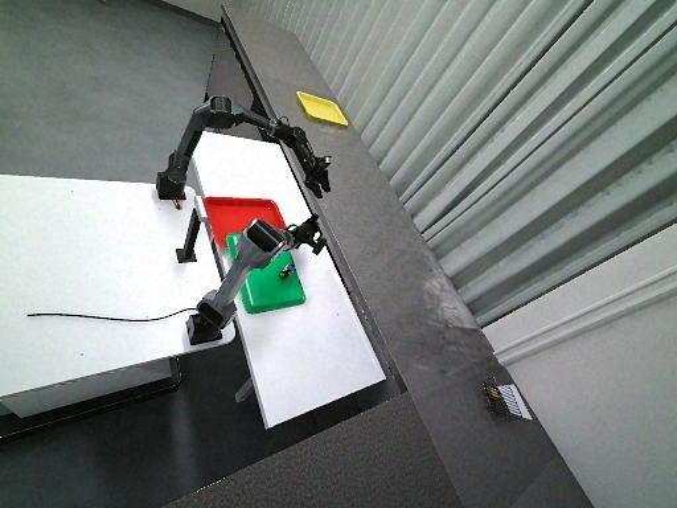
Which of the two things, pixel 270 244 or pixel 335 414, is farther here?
pixel 335 414

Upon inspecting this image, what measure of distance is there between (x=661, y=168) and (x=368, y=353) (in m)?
1.159

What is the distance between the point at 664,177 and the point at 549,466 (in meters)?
1.090

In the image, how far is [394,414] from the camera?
1000 millimetres

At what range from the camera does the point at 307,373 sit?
104.4cm

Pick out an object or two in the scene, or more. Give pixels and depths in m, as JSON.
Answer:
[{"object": "yellow tray", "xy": [319, 111], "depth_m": 2.045}]

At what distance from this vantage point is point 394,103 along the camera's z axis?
1.943 metres

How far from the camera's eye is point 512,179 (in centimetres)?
136.2

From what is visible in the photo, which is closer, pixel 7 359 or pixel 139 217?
pixel 7 359

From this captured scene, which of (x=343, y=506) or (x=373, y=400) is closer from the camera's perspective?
(x=343, y=506)

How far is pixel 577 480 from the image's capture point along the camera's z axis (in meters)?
1.215

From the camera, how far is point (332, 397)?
103.7cm

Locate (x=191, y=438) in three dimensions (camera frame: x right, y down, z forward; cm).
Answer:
(-65.8, 82.3, 140.1)

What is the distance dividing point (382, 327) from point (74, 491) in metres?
1.277

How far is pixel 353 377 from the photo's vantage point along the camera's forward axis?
111.8 centimetres

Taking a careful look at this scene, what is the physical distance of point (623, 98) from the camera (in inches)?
42.78

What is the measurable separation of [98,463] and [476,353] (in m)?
1.588

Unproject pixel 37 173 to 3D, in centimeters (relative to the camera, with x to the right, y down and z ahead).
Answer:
(-170.9, -45.4, 178.3)
